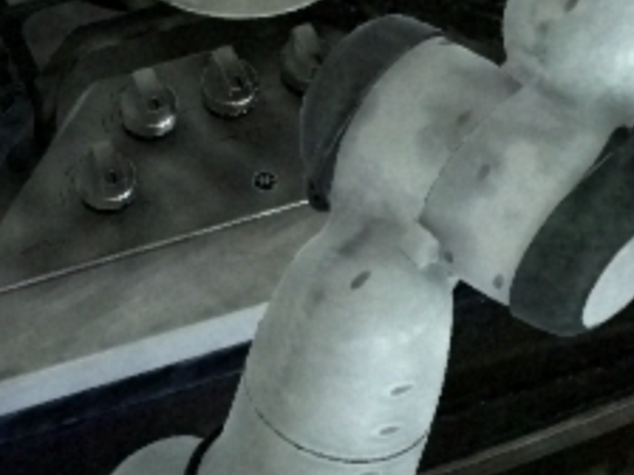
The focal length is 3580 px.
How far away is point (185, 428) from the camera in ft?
8.54

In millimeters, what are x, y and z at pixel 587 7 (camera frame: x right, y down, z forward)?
(147, -125, 1942)

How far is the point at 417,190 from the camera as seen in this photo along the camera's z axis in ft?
6.38

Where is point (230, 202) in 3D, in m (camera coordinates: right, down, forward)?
(-0.061, -0.025, 2.547)

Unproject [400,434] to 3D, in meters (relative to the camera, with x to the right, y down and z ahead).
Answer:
(0.046, 0.108, 1.975)

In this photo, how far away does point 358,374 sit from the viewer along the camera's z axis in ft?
6.35

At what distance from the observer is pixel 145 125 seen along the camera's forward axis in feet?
8.37

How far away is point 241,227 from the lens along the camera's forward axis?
100.14 inches

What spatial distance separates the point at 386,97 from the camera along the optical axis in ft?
6.42

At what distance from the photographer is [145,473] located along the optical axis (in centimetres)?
213.8

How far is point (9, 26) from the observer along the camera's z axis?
8.559 feet

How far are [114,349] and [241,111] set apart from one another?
0.21m

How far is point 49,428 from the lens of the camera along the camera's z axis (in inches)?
99.86
